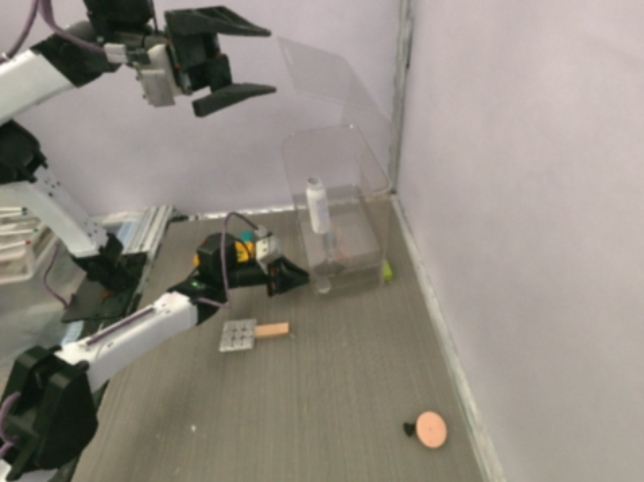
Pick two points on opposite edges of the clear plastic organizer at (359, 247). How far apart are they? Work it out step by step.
Actual span ≈ 50.9 cm
Edge pixels: (333, 52), (344, 300)
Span in the image = √((344 - 333)² + (300 - 52)²) = 248 px
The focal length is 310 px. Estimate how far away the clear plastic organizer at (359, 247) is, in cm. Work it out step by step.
Distance = focal length × actual span / span in the image = 310 × 50.9 / 248 = 63.6 cm
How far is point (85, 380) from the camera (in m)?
0.38
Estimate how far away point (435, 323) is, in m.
0.73
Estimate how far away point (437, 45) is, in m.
0.59
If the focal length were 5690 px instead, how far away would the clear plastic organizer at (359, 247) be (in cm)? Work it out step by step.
Distance = focal length × actual span / span in the image = 5690 × 50.9 / 248 = 1167.8 cm
